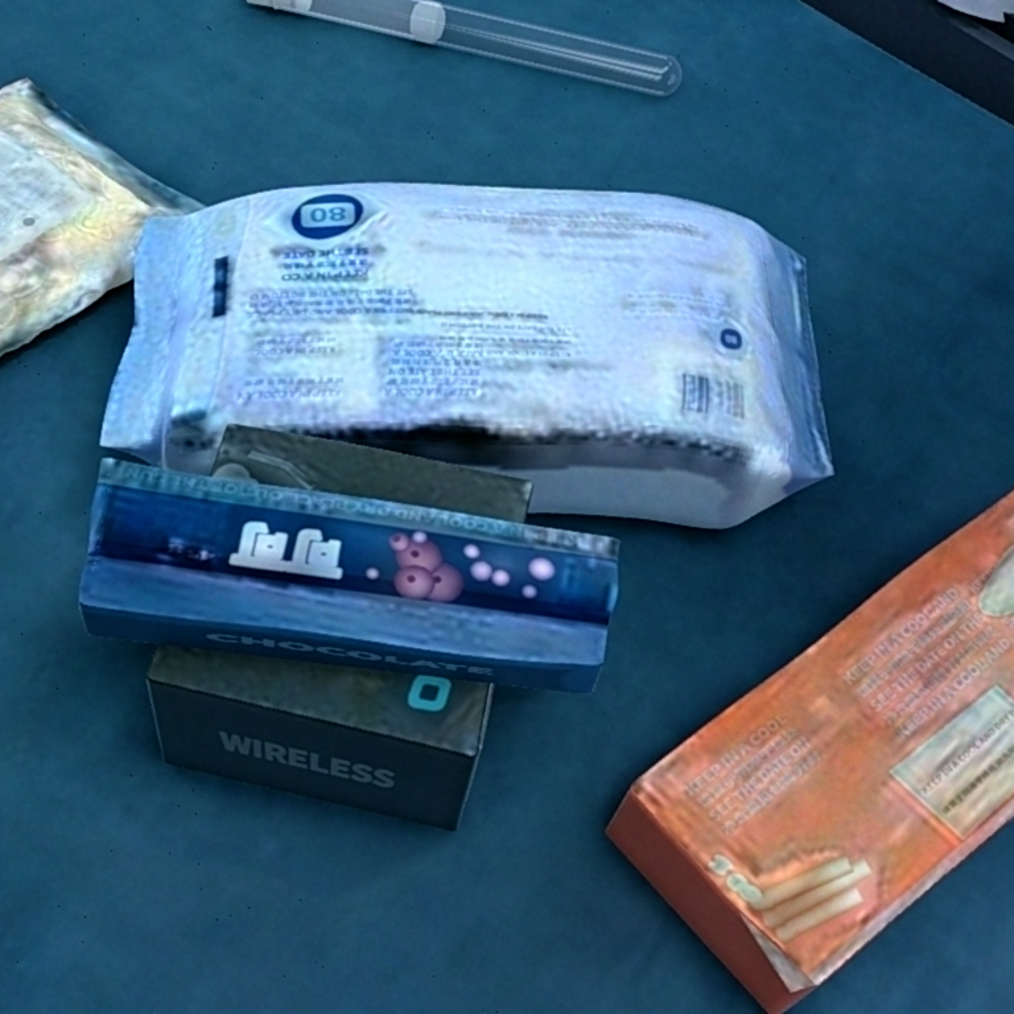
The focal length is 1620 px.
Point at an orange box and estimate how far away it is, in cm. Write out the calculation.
Position in the image: (833, 770)
Endpoints: (833, 628), (1003, 826)
Span in pixels = sqrt((1003 - 833)^2 + (826 - 628)^2) = 261 px
Real span ≈ 8.6 cm
Distance = focal length * real span / span in pixels = 1620 * 8.6 / 261 = 53.4 cm
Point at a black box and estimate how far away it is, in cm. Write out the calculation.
Position in the image: (221, 710)
Endpoints: (149, 692), (479, 758)
Span in pixels = sqrt((479 - 149)^2 + (758 - 692)^2) = 337 px
Real span ≈ 10.6 cm
Distance = focal length * real span / span in pixels = 1620 * 10.6 / 337 = 51.0 cm
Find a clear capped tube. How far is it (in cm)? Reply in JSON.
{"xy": [615, 67], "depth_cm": 72.9}
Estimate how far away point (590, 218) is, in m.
0.600
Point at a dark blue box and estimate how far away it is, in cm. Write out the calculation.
Position in the image: (157, 572)
Endpoints: (89, 545), (608, 625)
Span in pixels = sqrt((608 - 89)^2 + (625 - 545)^2) = 525 px
Real span ≈ 16.1 cm
Distance = focal length * real span / span in pixels = 1620 * 16.1 / 525 = 49.7 cm
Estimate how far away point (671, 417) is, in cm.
56.7
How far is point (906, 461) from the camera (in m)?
0.665
